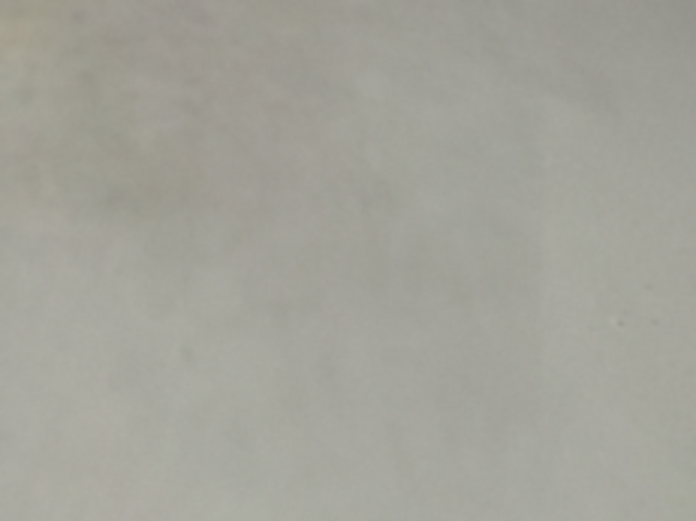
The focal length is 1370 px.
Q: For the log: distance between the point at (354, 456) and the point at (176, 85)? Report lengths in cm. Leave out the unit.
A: 17.0
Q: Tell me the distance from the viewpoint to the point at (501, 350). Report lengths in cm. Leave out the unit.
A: 41.8
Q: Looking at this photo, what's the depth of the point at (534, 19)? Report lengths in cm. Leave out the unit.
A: 53.9
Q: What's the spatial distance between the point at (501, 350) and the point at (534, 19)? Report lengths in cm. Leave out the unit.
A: 17.2
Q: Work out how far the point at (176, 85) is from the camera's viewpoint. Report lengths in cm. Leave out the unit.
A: 49.1
